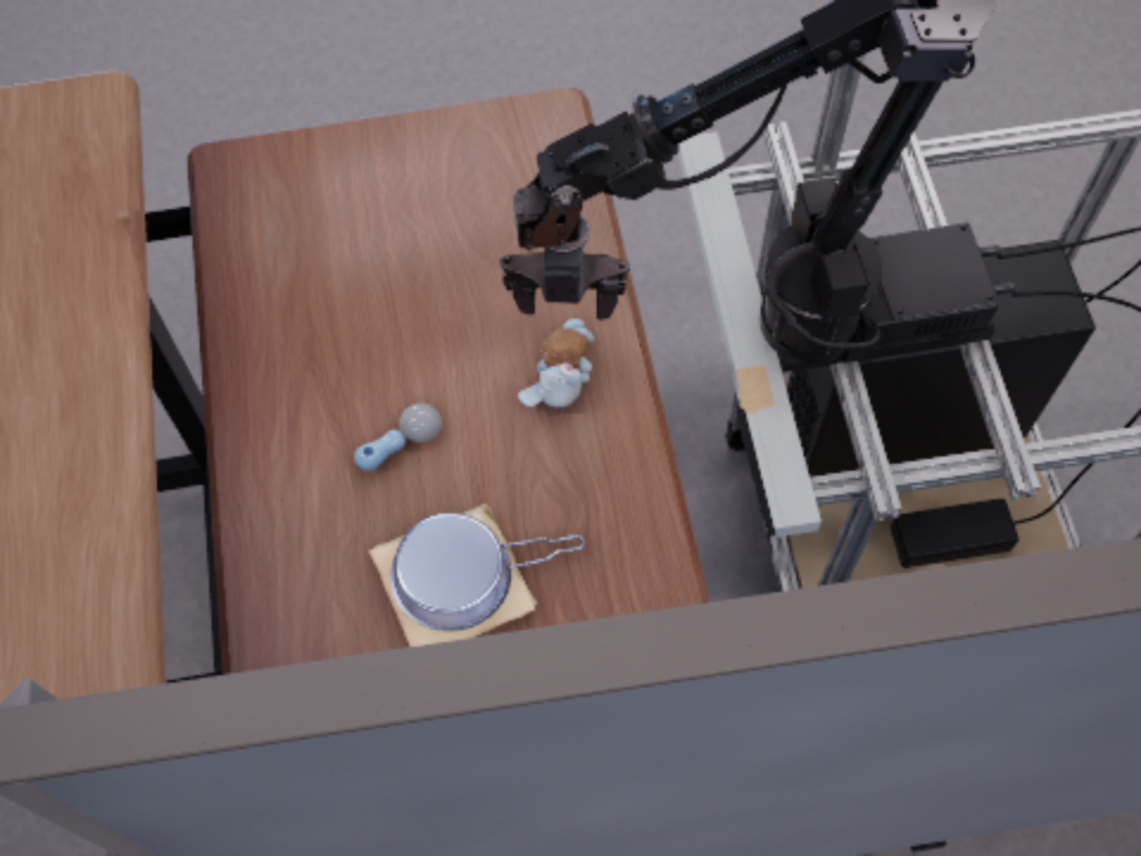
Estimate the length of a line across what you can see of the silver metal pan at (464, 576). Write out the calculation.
Real span ≈ 7.6 cm
Opposite edges: (474, 624), (492, 531)
Span in the image = √((492 − 474)² + (624 − 531)²) = 95 px
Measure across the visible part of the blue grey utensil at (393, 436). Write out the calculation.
Real span ≈ 8.1 cm
Opposite edges: (354, 457), (437, 413)
Span in the image = √((437 − 354)² + (457 − 413)²) = 94 px
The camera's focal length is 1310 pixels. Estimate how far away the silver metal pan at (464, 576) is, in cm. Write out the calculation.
Depth = focal length × real span ÷ span in the image = 1310 × 7.6 ÷ 95 = 104.8 cm
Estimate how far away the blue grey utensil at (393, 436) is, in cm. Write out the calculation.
Depth = focal length × real span ÷ span in the image = 1310 × 8.1 ÷ 94 = 112.9 cm
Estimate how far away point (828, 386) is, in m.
1.439
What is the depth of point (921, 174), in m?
1.258
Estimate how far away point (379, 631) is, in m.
1.056
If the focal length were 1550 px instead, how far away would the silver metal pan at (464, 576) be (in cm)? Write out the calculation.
Depth = focal length × real span ÷ span in the image = 1550 × 7.6 ÷ 95 = 124.0 cm
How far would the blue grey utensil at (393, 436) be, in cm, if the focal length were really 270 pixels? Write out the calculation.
Depth = focal length × real span ÷ span in the image = 270 × 8.1 ÷ 94 = 23.3 cm
